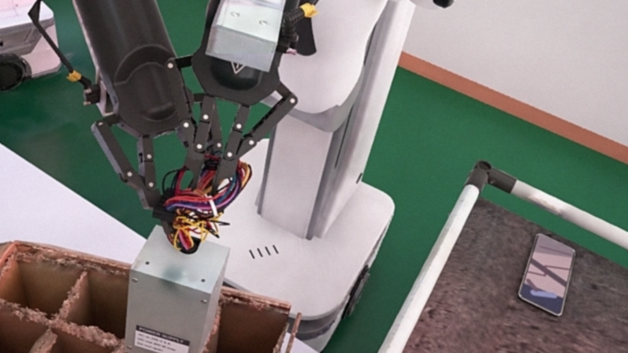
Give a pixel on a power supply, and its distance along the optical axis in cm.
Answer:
(183, 265), 60.9 cm

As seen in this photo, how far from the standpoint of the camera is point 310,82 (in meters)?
1.08

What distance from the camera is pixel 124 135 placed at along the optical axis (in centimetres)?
219.8

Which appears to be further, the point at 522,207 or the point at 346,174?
the point at 522,207

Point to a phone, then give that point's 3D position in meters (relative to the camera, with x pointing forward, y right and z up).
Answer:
[540, 274], at (1.047, 0.401, -0.174)

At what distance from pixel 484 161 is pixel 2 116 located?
1.77m

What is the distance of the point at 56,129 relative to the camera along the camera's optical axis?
2157mm

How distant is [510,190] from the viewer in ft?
3.64

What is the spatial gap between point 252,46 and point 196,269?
28.2 cm

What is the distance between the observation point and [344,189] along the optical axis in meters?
1.64

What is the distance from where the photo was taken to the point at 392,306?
6.145ft

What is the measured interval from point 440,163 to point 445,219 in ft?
1.00

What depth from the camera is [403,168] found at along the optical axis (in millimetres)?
2339

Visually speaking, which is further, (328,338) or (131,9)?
(328,338)

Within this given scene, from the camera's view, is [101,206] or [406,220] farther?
[406,220]

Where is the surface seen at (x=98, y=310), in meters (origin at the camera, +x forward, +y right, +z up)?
(0.891, -0.317, -0.197)

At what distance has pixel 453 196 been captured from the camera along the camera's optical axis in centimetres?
227.5

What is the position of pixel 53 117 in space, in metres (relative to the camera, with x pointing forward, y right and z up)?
(2.199, -0.950, 0.218)

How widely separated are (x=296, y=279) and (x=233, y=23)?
1.20 metres
